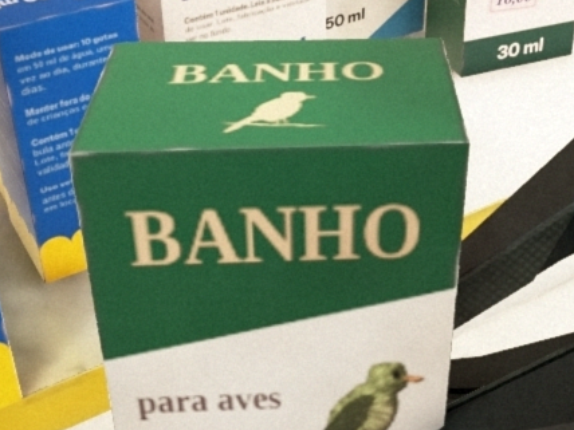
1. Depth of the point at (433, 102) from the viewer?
around 12.6 centimeters
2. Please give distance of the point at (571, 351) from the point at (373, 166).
around 4.7 centimeters
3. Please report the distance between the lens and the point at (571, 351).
around 14.1 centimeters
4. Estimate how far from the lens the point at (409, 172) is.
around 12.0 centimeters
